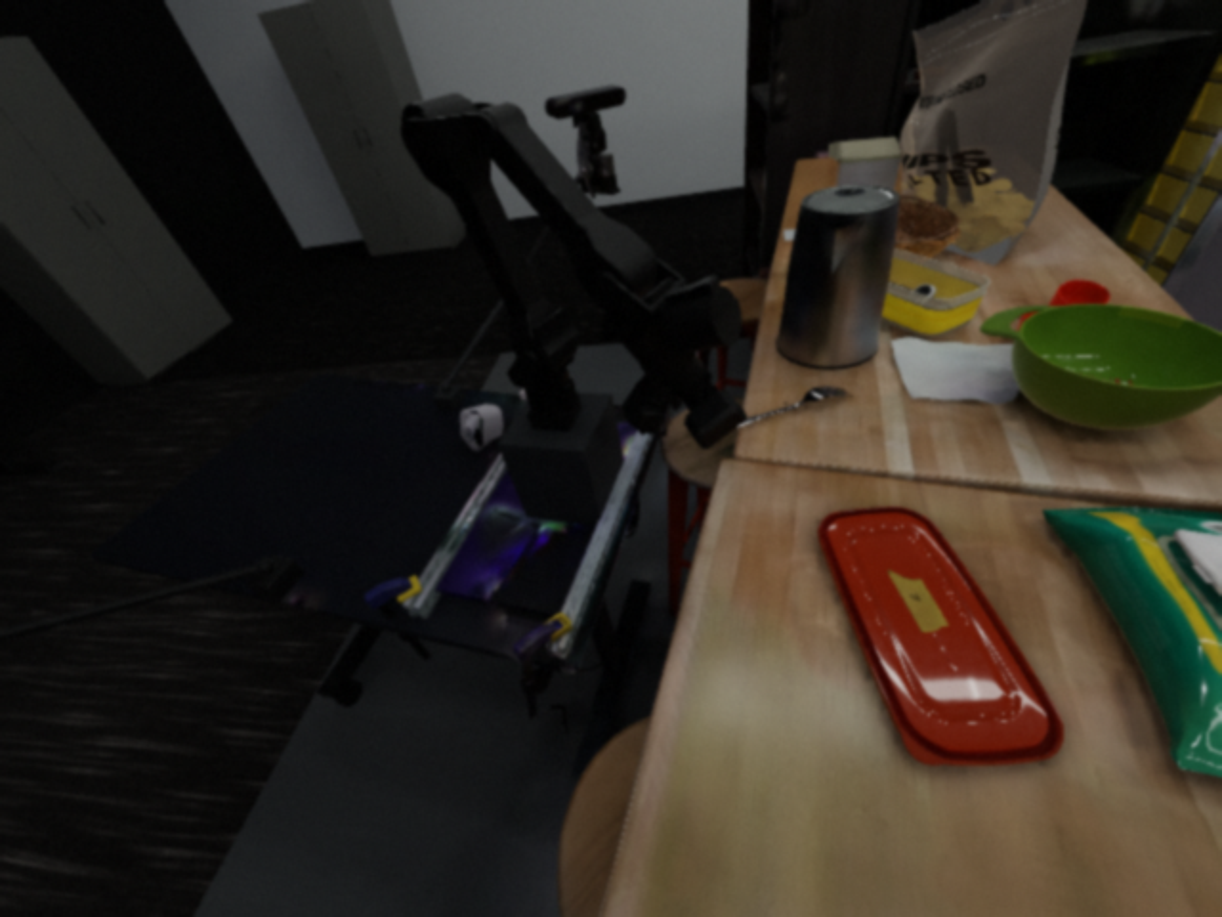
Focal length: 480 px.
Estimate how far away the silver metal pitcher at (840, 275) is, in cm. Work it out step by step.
True size ≈ 13.3 cm
Opposite edges: (788, 267), (887, 284)
Size in pixels = √((887 - 788)² + (284 - 267)²) = 100 px
Depth = focal length · true size / size in pixels = 480 · 13.3 / 100 = 63.8 cm
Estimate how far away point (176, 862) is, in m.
1.221
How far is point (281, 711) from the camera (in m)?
1.479
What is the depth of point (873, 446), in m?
0.599
